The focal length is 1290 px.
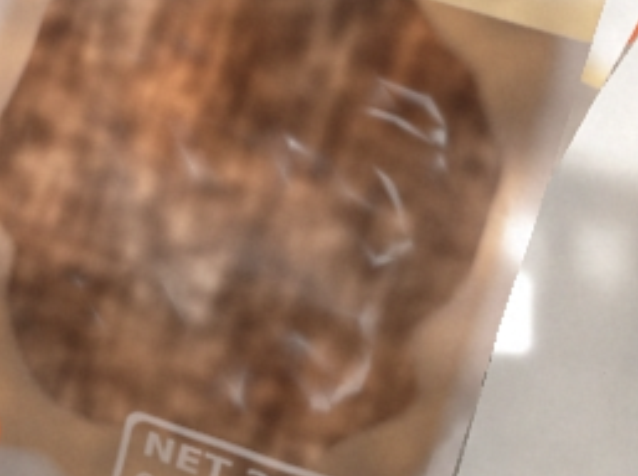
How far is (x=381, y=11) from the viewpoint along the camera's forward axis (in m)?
0.168

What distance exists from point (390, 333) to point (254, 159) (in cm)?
2.9

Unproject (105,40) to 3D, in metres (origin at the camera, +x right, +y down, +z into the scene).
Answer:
(-0.029, -0.027, 0.171)

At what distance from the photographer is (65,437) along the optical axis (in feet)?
0.588

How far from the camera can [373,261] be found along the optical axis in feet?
0.557

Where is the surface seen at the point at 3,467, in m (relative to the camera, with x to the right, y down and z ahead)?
(-0.044, 0.032, 0.181)

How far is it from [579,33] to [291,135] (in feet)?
0.128

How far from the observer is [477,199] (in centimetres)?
17.0

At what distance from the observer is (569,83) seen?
0.168 m

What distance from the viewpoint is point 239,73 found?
170 mm

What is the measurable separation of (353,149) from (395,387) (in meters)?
0.032

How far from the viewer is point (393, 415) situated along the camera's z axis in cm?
17.4

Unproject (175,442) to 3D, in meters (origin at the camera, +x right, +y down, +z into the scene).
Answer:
(-0.019, 0.027, 0.176)

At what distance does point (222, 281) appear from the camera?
0.566 ft

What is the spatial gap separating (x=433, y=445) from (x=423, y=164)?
0.037 metres

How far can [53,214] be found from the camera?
17.4cm
